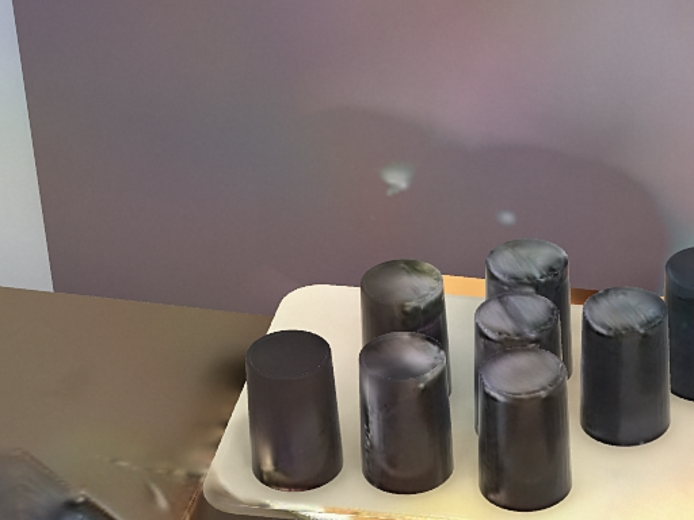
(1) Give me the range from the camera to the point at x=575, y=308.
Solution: It's about 2.1 m away.
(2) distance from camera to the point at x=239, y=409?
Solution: The camera is 2.0 m from the point at x=239, y=409.
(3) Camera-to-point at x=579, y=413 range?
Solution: About 2.0 m from the camera.
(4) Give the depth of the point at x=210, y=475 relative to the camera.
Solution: Its depth is about 2.0 m.
